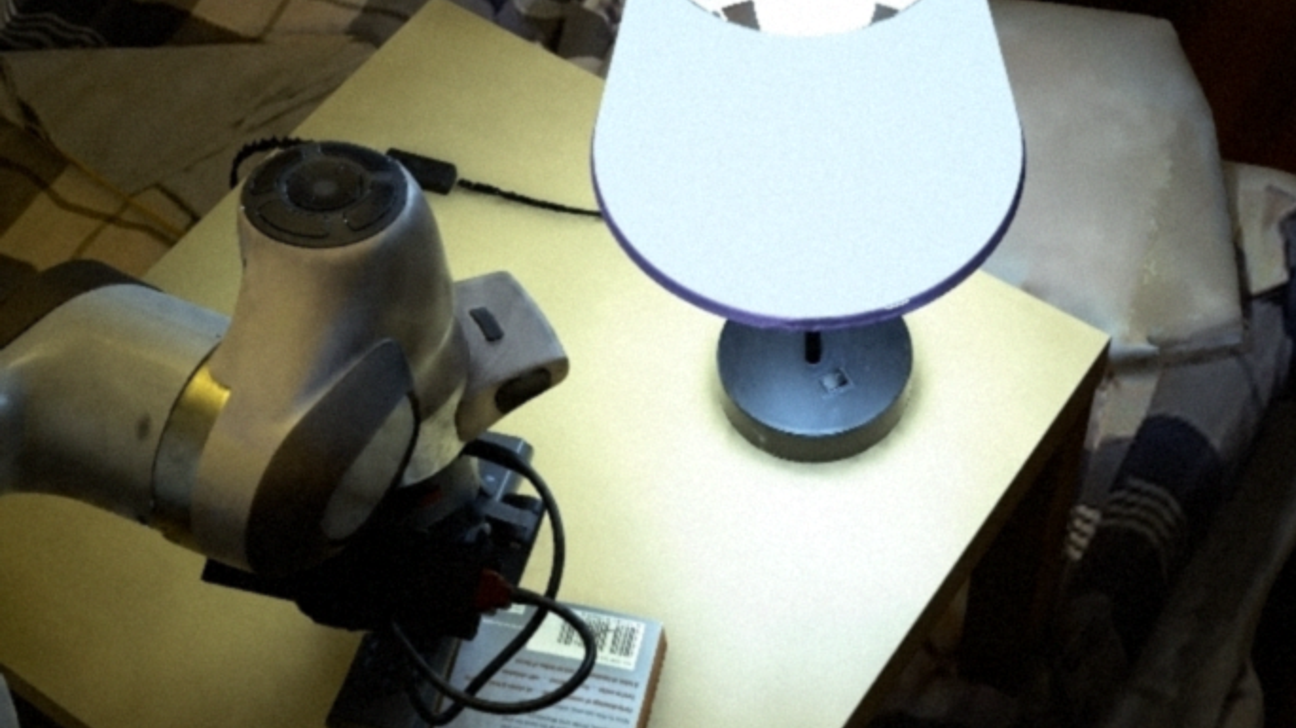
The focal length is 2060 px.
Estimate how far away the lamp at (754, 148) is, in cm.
104.7
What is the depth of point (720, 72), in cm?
93.1
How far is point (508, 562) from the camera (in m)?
1.06
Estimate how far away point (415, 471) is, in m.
0.97
